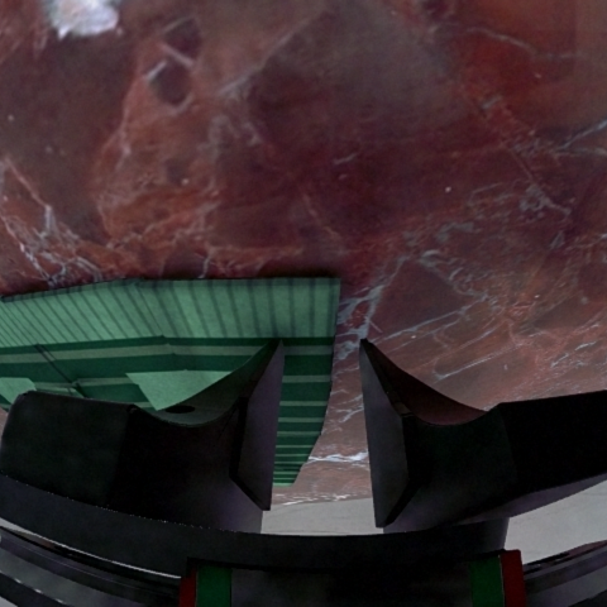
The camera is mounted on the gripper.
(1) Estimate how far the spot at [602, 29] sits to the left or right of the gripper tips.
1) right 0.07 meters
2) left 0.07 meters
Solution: 1
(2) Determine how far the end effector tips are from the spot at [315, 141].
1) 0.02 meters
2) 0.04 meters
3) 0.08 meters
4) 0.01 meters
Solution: 3
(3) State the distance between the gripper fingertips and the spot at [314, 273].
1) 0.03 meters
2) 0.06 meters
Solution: 1
